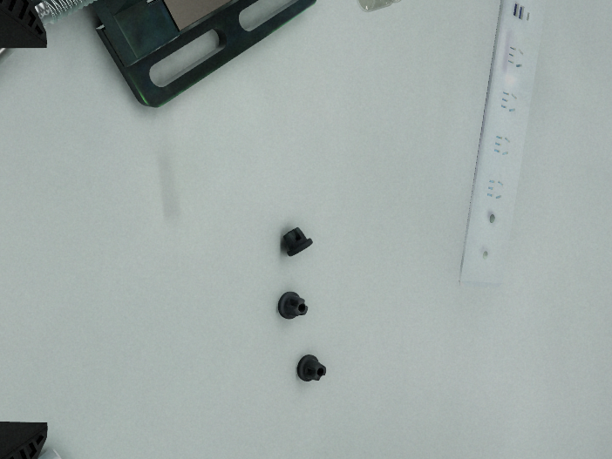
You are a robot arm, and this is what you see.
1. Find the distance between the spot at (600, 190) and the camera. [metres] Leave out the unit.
0.742
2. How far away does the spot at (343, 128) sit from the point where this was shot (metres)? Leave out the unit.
0.451
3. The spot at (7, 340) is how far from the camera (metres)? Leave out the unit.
0.301
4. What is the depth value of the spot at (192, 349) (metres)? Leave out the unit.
0.374
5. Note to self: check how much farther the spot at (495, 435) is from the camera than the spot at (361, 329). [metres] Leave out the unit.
0.143
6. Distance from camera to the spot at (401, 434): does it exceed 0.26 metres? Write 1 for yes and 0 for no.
1
